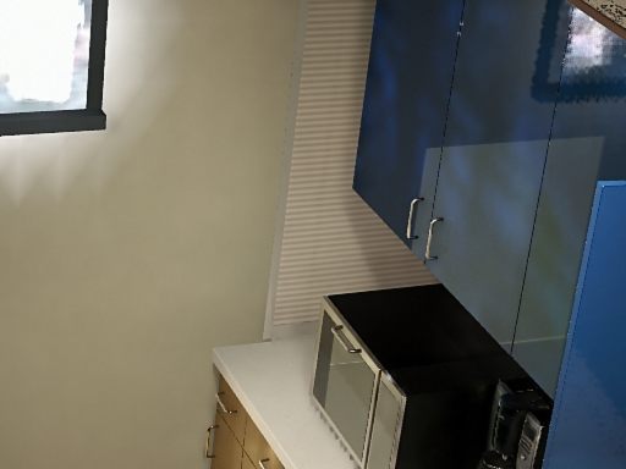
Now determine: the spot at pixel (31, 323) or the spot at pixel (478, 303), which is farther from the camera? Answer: The spot at pixel (31, 323)
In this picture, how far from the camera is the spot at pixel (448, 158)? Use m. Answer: 4.20 m
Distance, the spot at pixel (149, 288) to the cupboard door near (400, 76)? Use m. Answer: 0.96 m
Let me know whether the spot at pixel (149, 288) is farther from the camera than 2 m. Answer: Yes
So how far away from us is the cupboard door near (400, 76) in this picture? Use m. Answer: 4.39 m
